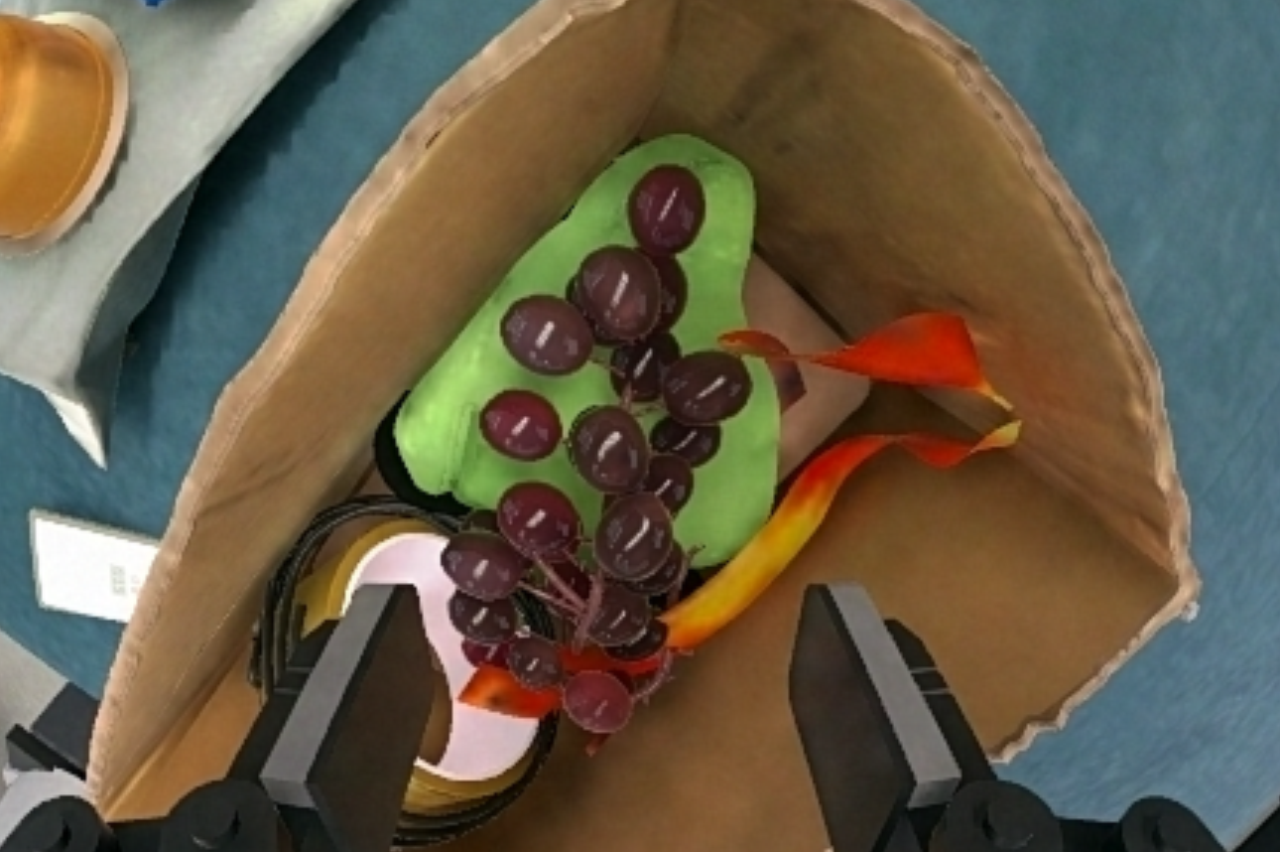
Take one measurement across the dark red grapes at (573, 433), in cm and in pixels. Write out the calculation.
True span: about 6.1 cm
Edges: (479, 412), (707, 464)
Span in pixels = sqrt((707 - 479)^2 + (464 - 412)^2) = 234 px
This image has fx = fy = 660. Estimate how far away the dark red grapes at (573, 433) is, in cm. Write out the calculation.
Depth = focal length * true span / span in pixels = 660 * 6.1 / 234 = 17.2 cm
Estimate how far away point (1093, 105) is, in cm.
17.3
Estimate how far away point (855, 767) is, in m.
0.067
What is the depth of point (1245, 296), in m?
0.200
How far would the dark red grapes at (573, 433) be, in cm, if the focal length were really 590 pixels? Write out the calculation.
Depth = focal length * true span / span in pixels = 590 * 6.1 / 234 = 15.4 cm
